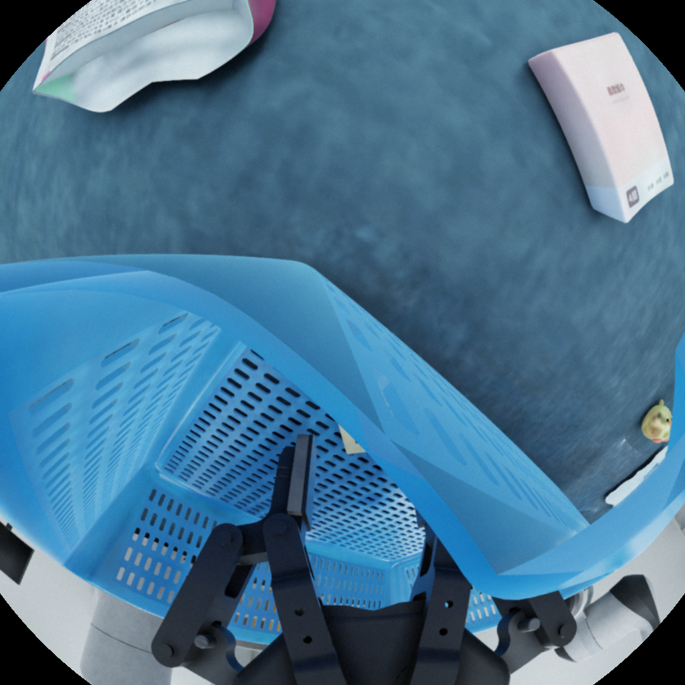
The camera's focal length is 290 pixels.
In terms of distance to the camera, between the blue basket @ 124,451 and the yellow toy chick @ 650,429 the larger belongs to the yellow toy chick.
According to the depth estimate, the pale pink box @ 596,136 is 5.8 cm from the camera.
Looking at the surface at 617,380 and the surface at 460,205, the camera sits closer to the surface at 460,205.
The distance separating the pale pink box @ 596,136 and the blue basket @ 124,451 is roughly 22.5 cm.
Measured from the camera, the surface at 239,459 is 16.0 cm away.
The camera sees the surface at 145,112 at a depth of 7.2 cm.
